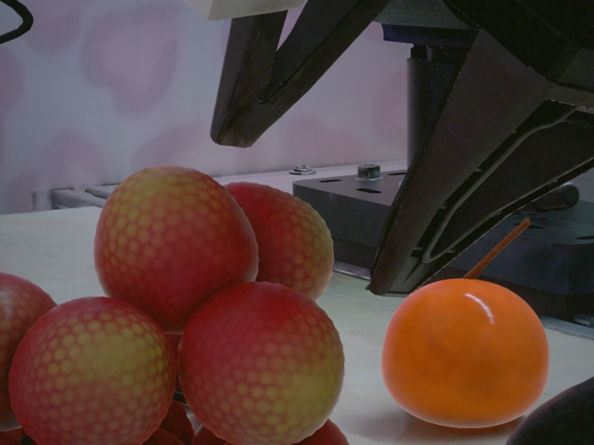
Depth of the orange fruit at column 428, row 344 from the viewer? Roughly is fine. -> 0.68 metres.
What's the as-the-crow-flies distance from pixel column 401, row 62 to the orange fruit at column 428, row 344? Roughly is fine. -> 0.65 metres.
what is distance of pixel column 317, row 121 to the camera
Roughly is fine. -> 1.29 metres.
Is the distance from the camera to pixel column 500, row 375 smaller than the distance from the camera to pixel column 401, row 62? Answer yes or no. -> Yes.
